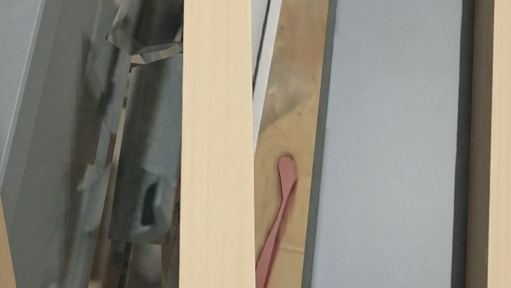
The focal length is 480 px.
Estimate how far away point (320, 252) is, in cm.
26.9
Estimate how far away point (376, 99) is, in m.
0.289
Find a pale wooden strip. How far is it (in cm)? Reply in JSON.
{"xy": [222, 66], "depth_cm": 18.0}
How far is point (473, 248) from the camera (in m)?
0.261
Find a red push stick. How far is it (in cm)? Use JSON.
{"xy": [264, 261], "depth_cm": 111.7}
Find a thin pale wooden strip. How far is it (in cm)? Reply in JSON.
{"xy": [489, 146], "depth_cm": 26.0}
